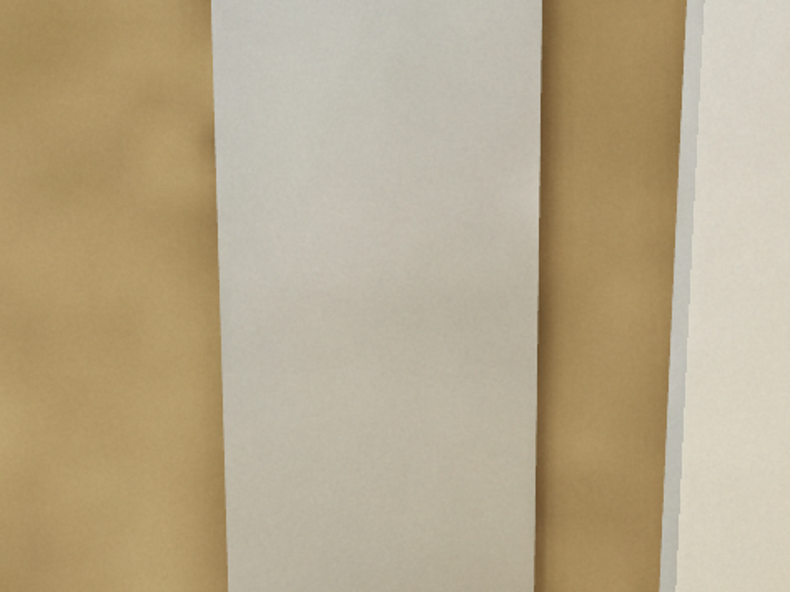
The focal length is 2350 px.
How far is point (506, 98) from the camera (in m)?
0.172
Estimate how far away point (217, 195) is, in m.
0.174
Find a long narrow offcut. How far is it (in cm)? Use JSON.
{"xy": [386, 88], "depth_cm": 17.2}
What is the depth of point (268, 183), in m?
0.174
